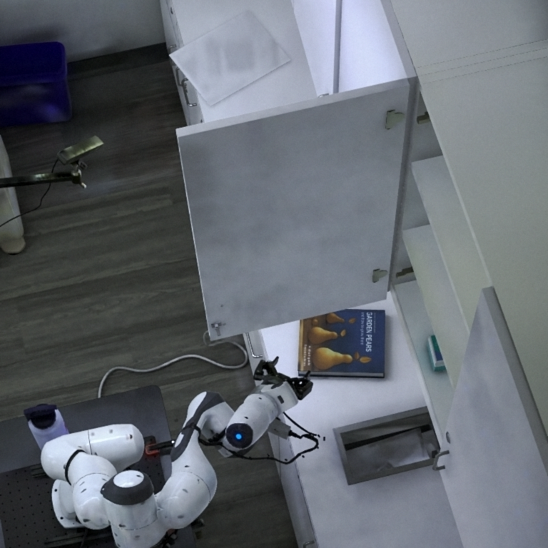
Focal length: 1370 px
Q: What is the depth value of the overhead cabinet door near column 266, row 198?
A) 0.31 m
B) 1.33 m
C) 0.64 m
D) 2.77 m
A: D)
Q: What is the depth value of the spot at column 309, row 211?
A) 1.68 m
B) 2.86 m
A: B)
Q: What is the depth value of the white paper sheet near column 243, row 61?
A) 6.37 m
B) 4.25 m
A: B)
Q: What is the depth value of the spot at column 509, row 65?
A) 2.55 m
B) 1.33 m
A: A)
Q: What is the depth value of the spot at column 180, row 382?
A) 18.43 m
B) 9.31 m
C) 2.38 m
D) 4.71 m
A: D)
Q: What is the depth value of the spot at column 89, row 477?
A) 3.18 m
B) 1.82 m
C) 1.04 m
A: A)
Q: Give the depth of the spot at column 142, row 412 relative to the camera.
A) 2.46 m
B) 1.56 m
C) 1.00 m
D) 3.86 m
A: D)
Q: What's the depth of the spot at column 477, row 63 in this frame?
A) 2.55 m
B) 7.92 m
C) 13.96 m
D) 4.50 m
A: A)
